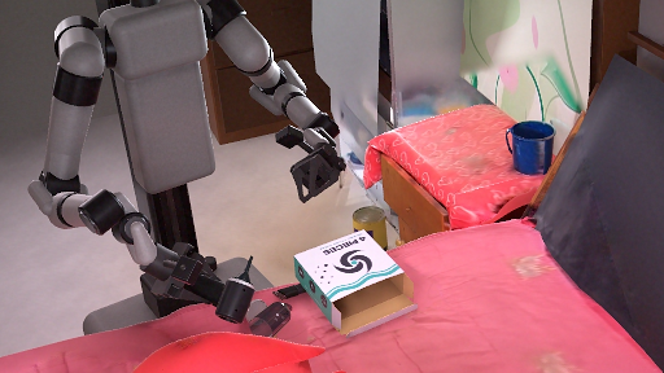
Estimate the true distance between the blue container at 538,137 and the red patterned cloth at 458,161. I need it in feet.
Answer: I'd say 0.6 feet.
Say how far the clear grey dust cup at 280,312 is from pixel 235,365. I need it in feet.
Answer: Straight line: 1.3 feet.
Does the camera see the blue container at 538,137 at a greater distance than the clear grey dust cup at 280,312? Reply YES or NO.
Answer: YES.
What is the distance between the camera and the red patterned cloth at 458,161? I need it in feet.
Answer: It's about 7.7 feet away.
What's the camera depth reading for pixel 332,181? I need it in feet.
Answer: It's roughly 6.8 feet from the lens.
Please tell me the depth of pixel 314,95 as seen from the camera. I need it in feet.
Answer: Depth: 12.6 feet.
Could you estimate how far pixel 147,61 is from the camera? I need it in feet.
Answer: Roughly 7.0 feet from the viewpoint.
